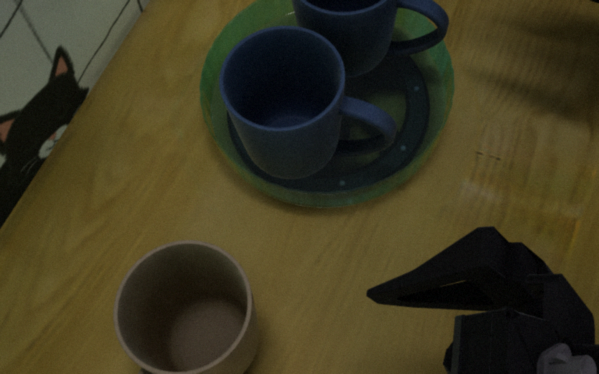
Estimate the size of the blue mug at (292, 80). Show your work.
Actual size ~ 10.8 cm
Endpoints: (266, 28), (331, 156)
Size in the image = sqrt((331 - 266)**2 + (156 - 28)**2) = 144 px
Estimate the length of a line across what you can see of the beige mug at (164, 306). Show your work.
Actual size ~ 9.0 cm
Endpoints: (113, 306), (255, 306)
Size in the image = 255 - 113 = 142 px
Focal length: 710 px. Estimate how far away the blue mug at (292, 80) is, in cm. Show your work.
Depth = focal length * actual size / size in the image = 710 * 10.8 / 144 = 53.3 cm
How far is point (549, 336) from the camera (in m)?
0.220
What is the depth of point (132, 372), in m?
0.531
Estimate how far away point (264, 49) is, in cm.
52.9
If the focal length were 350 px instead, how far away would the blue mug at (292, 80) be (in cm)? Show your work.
Depth = focal length * actual size / size in the image = 350 * 10.8 / 144 = 26.3 cm
